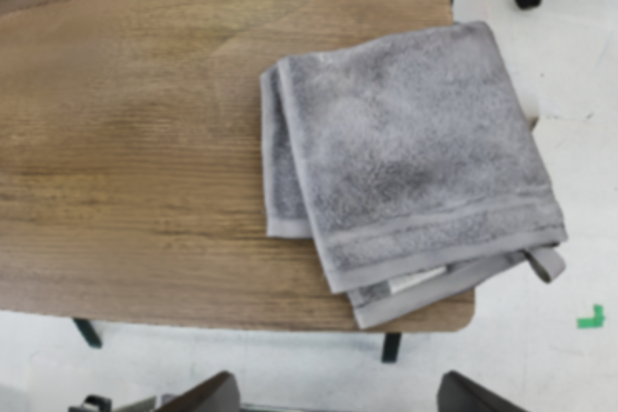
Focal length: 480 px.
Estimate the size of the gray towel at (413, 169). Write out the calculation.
Real span: about 19.0 cm
Endpoints: (264, 206), (534, 141)
Span in the image = sqrt((534 - 264)^2 + (206 - 141)^2) = 278 px
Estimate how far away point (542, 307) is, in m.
0.992
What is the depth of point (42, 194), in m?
0.325
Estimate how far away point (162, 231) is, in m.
0.317
